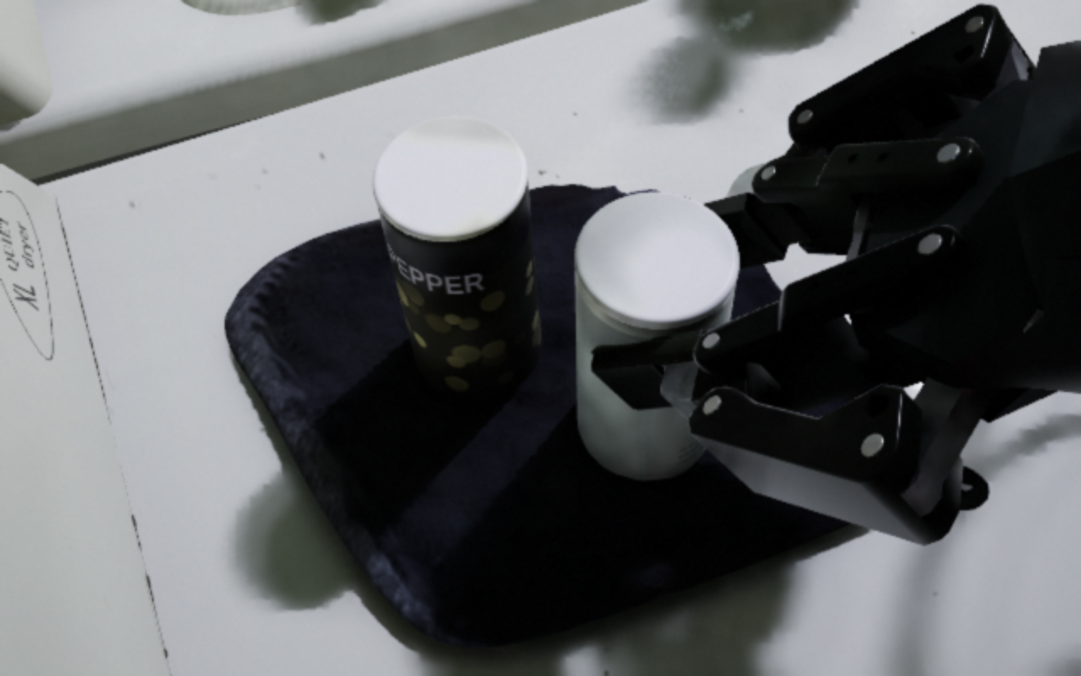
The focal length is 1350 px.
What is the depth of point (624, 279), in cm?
33.9
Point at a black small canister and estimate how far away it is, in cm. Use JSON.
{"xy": [475, 254], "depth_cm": 35.8}
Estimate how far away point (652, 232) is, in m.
0.347
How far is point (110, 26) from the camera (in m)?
0.515
